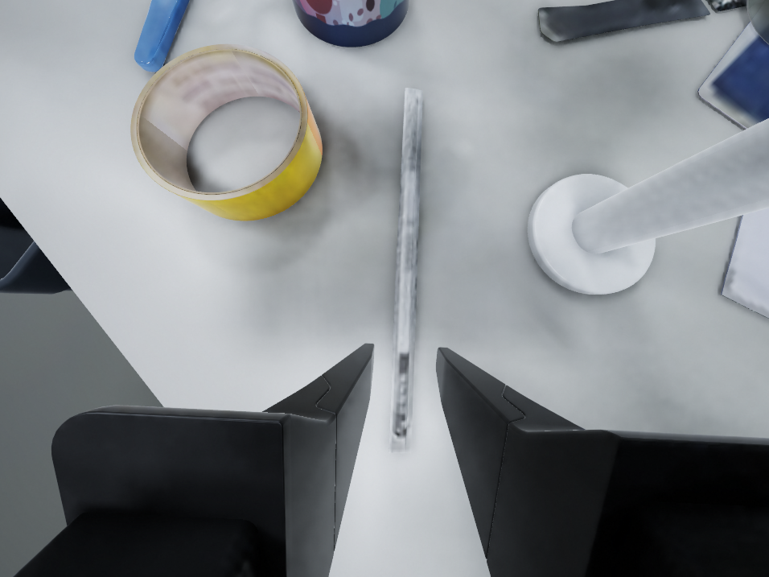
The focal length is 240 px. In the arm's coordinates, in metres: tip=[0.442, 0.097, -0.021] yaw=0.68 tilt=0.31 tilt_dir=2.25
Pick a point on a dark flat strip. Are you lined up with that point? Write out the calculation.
Dark flat strip: at (625, 11)
Spot straight below the gripper: (401, 345)
Offset right in the image ≈ 0.146 m
Offset up in the image ≈ 0.231 m
Image right, in the arm's axes = (cos(yaw), sin(yaw)) = (cos(0.68), sin(0.68)) = (0.778, 0.629)
Image up, in the arm's axes = (-sin(yaw), cos(yaw)) = (-0.629, 0.778)
Move = offset right · image right + offset up · image up = 0.146 · (0.778, 0.629) + 0.231 · (-0.629, 0.778) = (-0.032, 0.272) m
Goal = tip + move = (0.442, 0.097) + (-0.032, 0.272) = (0.410, 0.369) m
Length of the move = √((-0.032)² + 0.272²) = 0.274 m
Lined up (within 0.02 m)? 0.274 ≥ 0.02, so no
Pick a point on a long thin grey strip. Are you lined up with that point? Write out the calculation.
Long thin grey strip: at (402, 410)
Spot straight below the gripper: (401, 345)
Offset right in the image ≈ 0.002 m
Offset up in the image ≈ -0.032 m
Image right, in the arm's axes = (cos(yaw), sin(yaw)) = (cos(0.68), sin(0.68)) = (0.778, 0.629)
Image up, in the arm's axes = (-sin(yaw), cos(yaw)) = (-0.629, 0.778)
Move = offset right · image right + offset up · image up = 0.002 · (0.778, 0.629) + (-0.032) · (-0.629, 0.778) = (0.022, -0.024) m
Goal = tip + move = (0.442, 0.097) + (0.022, -0.024) = (0.464, 0.073) m
Length of the move = √(0.022² + (-0.024)²) = 0.033 m
Lined up (within 0.02 m)? 0.033 ≥ 0.02, so no
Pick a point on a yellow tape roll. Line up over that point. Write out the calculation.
Yellow tape roll: at (203, 78)
Spot straight below the gripper: (401, 345)
Offset right in the image ≈ -0.120 m
Offset up in the image ≈ 0.144 m
Image right, in the arm's axes = (cos(yaw), sin(yaw)) = (cos(0.68), sin(0.68)) = (0.778, 0.629)
Image up, in the arm's axes = (-sin(yaw), cos(yaw)) = (-0.629, 0.778)
Move = offset right · image right + offset up · image up = -0.120 · (0.778, 0.629) + 0.144 · (-0.629, 0.778) = (-0.184, 0.037) m
Goal = tip + move = (0.442, 0.097) + (-0.184, 0.037) = (0.258, 0.134) m
Length of the move = √((-0.184)² + 0.037²) = 0.188 m
Lined up before the move (within 0.02 m)? 0.188 ≥ 0.02, so no
